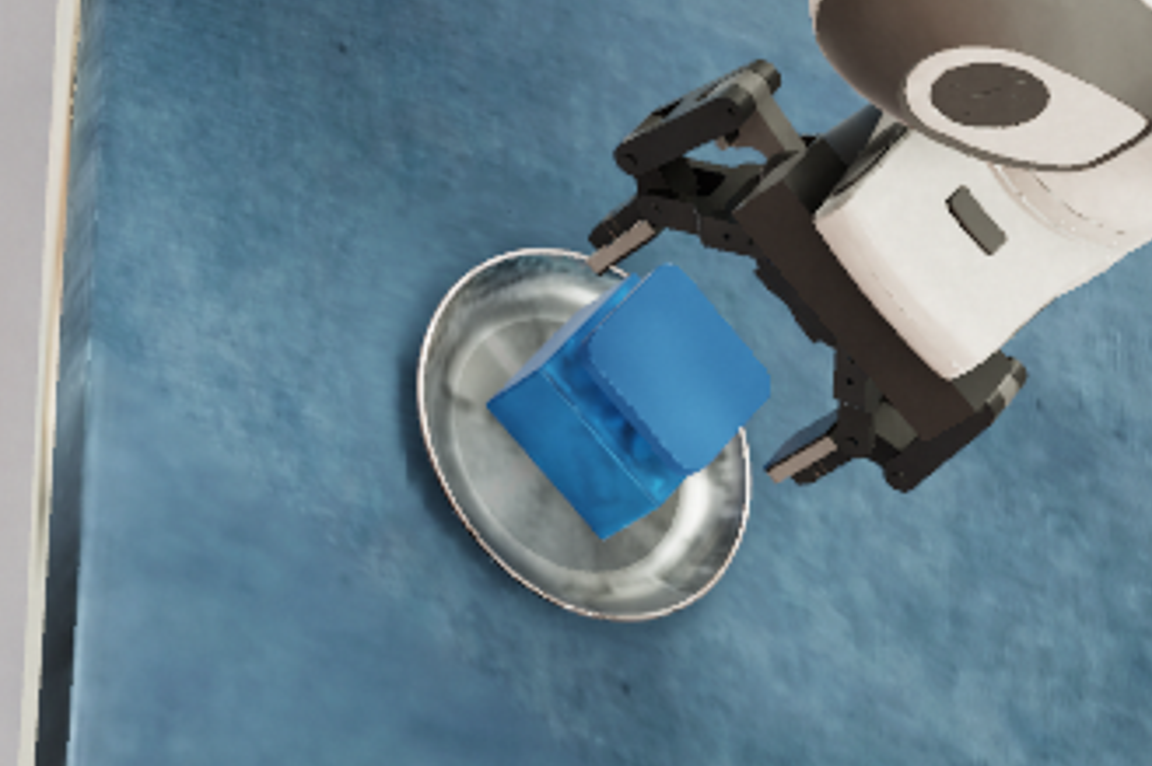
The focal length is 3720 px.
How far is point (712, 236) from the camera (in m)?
1.192
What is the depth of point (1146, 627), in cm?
144.8
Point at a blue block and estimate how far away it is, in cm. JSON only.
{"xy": [653, 365], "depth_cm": 125.2}
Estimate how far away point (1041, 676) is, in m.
1.403
